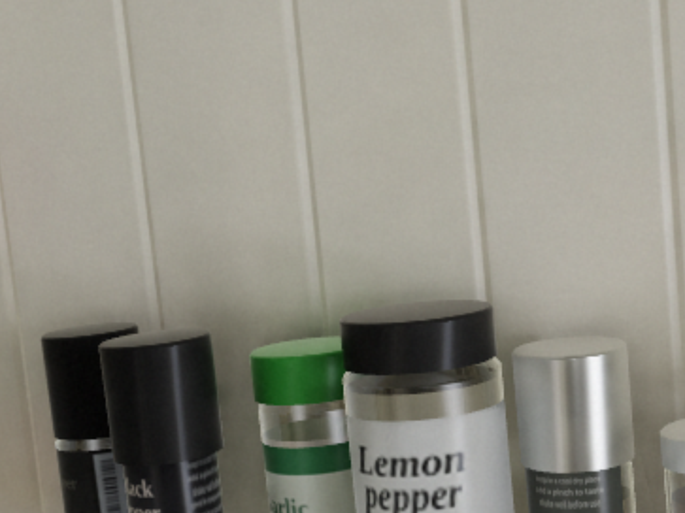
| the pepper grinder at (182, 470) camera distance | 22 inches. |
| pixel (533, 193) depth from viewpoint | 23 inches. |
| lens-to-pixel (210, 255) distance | 25 inches. |
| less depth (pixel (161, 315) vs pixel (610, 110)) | Pixel (610, 110). |
